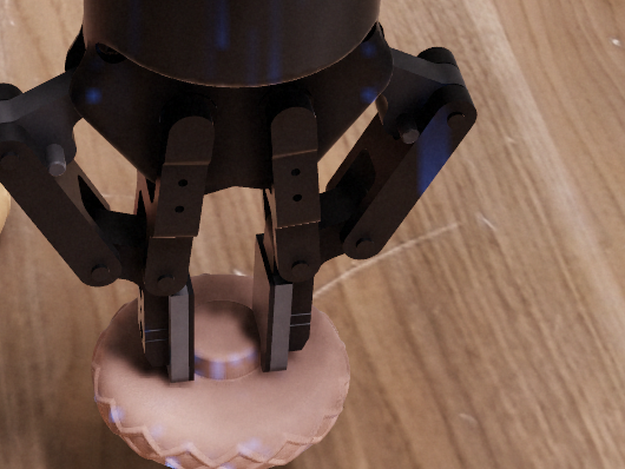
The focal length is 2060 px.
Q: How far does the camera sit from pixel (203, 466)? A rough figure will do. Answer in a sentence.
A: Pixel (203, 466) is at a depth of 59 cm.
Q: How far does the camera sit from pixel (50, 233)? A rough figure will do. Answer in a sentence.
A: Pixel (50, 233) is at a depth of 54 cm.
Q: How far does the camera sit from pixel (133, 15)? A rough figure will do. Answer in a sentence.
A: Pixel (133, 15) is at a depth of 49 cm.
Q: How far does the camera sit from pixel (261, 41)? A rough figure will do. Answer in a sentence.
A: Pixel (261, 41) is at a depth of 48 cm.
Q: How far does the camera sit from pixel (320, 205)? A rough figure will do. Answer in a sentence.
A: Pixel (320, 205) is at a depth of 55 cm.
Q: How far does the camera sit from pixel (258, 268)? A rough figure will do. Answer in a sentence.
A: Pixel (258, 268) is at a depth of 59 cm.
